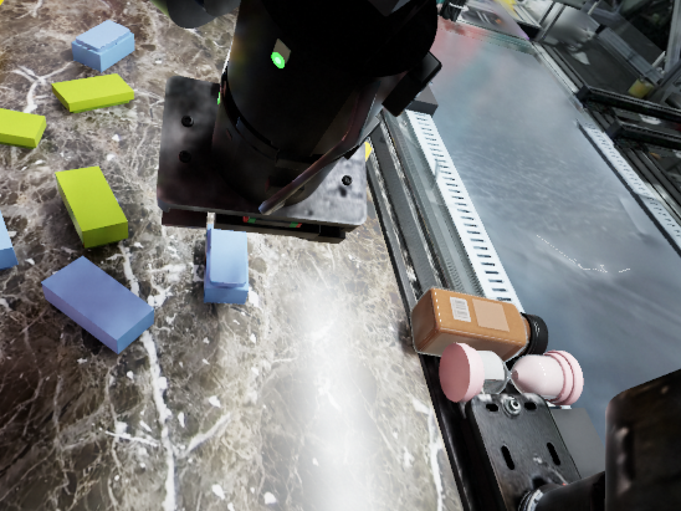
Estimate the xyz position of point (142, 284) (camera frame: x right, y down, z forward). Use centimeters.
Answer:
(-14.7, 2.1, 32.8)

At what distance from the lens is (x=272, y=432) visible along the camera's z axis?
0.29 m

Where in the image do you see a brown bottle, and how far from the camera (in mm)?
(477, 318), 354 mm

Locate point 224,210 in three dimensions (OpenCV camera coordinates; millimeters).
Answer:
(-54, -21, 207)

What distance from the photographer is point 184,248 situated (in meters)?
0.36

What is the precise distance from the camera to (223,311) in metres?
0.34

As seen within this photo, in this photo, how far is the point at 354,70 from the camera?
12.2 centimetres

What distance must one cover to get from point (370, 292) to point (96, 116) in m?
0.31

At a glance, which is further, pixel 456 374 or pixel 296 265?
pixel 296 265

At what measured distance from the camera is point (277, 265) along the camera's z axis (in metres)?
0.38

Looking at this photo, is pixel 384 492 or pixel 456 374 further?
pixel 456 374

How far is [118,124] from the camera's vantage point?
0.43 meters

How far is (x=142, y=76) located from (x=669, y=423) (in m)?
0.53

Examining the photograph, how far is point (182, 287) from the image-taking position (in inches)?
13.26

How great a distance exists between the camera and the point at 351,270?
405 mm

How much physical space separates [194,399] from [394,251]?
0.764ft

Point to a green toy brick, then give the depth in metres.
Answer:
(0,119), 0.364 metres

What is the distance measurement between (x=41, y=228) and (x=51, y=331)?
91mm
